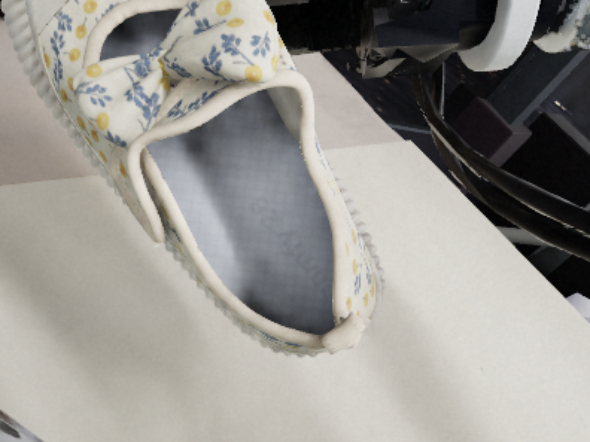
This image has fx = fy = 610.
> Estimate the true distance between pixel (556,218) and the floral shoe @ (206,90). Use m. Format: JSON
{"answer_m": 0.099}
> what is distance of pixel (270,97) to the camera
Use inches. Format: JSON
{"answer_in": 8.8}
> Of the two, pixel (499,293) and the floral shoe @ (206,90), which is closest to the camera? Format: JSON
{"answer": "floral shoe @ (206,90)"}
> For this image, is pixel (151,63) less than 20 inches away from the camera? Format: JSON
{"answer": true}
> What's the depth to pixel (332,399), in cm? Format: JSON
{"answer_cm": 37.2}
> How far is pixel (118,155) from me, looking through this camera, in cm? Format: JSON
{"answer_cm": 18.0}
